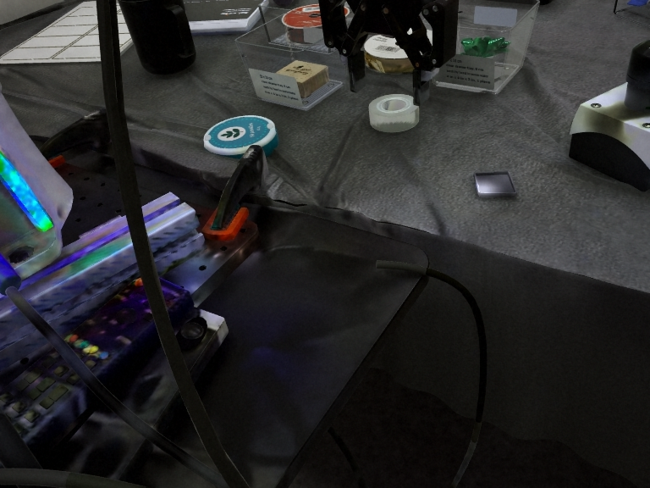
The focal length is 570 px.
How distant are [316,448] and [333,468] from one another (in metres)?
0.06

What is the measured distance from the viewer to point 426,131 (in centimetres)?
59.4

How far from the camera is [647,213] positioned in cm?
45.3

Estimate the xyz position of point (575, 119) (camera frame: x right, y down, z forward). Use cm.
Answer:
(21.8, -10.9, 49.8)

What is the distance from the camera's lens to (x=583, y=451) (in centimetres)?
54.8

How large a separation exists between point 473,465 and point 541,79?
0.73 m

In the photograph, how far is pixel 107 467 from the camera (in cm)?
32.1

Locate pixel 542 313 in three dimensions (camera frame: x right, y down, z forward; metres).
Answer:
(0.173, 0.055, 0.455)

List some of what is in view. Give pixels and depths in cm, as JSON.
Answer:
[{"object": "clear bin", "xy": [275, 66], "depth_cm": 63.4}, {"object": "white tape", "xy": [392, 107], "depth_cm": 62.5}, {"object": "black mug", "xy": [156, 32], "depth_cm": 75.1}, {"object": "white label sheet", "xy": [56, 42], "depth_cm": 96.1}, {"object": "small square tray", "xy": [496, 189], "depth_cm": 49.9}]

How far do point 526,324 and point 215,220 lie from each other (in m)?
0.27

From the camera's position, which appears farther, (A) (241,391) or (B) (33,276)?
(B) (33,276)

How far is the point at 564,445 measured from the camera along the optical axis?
42.23 inches

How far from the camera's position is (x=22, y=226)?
38.8 centimetres

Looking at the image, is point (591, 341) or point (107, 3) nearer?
point (107, 3)

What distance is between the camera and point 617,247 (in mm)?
427

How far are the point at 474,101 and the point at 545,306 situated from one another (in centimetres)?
27.0

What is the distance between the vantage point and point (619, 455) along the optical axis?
0.52m

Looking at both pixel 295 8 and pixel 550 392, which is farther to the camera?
pixel 295 8
